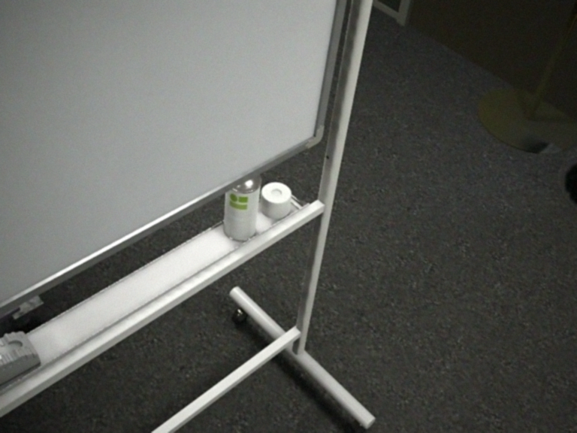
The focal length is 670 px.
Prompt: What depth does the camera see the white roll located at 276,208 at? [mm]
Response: 1331mm

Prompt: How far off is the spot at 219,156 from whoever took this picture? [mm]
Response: 1045mm

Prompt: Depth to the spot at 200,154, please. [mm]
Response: 1008mm

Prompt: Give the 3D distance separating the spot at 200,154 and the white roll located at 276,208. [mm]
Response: 349mm

